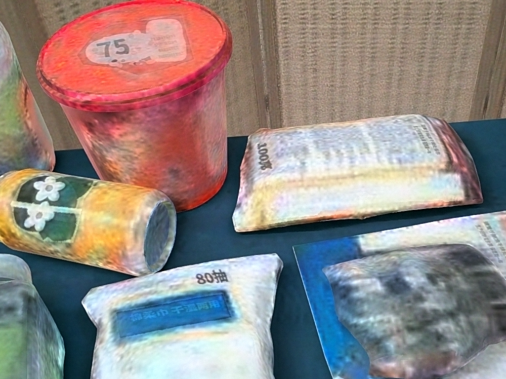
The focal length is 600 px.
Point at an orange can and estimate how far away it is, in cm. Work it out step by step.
Position in the image: (99, 233)
Opposite edges: (78, 262), (92, 178)
Apparent span = √((92 − 78)² + (262 − 178)²) = 85 px
Real span ≈ 5.1 cm
Depth = focal length × real span ÷ apparent span = 600 × 5.1 ÷ 85 = 36.0 cm
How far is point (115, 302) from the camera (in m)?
0.337
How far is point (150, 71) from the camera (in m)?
0.345
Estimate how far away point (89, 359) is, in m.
0.334
